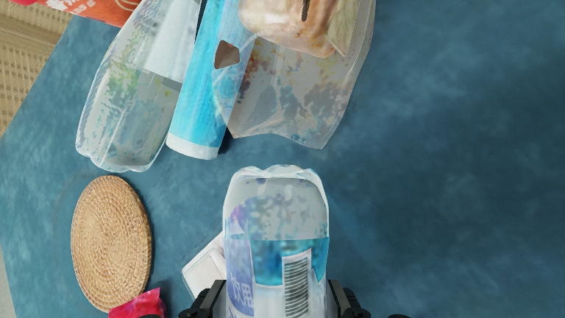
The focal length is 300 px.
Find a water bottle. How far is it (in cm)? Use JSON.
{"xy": [286, 238], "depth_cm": 14.7}
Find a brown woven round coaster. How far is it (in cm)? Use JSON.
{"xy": [118, 276], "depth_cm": 33.9}
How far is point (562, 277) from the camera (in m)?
0.160
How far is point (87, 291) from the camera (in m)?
0.369
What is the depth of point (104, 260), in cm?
35.3
